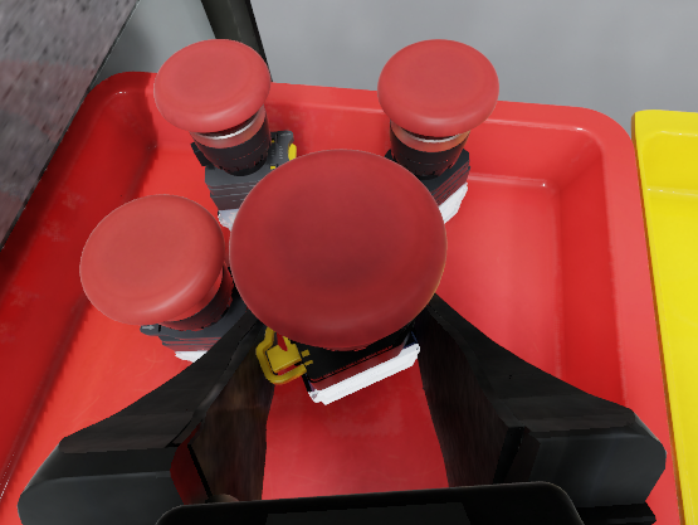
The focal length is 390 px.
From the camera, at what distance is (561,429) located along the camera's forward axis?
5.2 cm

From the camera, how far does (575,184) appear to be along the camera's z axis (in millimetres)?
176

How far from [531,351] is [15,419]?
0.683ft

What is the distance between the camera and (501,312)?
16.5 cm

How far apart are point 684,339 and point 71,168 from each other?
0.886 feet

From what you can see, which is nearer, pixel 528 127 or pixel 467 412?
pixel 467 412

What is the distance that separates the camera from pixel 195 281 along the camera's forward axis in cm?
9.7

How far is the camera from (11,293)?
15.4cm

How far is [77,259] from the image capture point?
0.178 metres

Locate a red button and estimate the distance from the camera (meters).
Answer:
[357, 275], 0.060 meters

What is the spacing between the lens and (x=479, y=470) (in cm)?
6.6

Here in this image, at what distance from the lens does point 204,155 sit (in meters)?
0.150

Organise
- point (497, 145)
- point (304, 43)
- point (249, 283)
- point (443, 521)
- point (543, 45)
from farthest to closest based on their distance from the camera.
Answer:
point (304, 43) → point (543, 45) → point (497, 145) → point (249, 283) → point (443, 521)

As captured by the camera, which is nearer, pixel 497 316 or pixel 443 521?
pixel 443 521

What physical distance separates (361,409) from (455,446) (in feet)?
0.246

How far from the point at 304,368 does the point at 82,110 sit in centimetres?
18.0

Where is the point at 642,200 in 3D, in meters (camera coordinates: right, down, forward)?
(0.115, -0.023, 0.154)

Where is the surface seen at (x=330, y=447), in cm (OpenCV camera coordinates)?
(-0.7, 7.2, 14.6)
